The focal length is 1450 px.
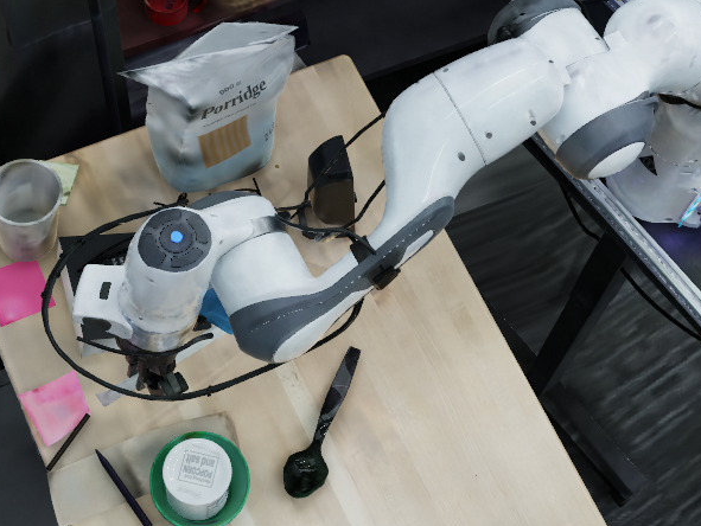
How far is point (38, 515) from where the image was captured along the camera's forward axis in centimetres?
273.6

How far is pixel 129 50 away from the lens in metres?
2.27

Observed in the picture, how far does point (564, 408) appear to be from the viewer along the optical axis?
2.83m

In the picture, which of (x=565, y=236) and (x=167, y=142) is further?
(x=565, y=236)

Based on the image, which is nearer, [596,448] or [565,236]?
[596,448]

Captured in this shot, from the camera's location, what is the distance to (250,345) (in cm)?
144.3

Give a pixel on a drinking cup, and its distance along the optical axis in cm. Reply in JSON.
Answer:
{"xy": [16, 211], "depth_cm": 187.2}

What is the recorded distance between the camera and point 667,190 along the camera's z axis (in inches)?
78.48

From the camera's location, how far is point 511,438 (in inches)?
71.51

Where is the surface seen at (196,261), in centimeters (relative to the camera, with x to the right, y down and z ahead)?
(-14.9, -0.2, 139.6)

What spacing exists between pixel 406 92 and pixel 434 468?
53.7 centimetres

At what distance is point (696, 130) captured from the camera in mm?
1861

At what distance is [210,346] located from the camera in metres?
1.83

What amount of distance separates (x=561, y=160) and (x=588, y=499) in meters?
0.48

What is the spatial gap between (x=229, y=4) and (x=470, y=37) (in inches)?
23.11

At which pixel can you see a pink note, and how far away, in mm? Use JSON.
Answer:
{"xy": [13, 282], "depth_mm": 1841}

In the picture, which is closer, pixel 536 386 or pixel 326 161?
pixel 326 161

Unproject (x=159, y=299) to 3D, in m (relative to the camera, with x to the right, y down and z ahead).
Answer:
(-0.188, 0.036, 1.426)

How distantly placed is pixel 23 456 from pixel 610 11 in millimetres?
1397
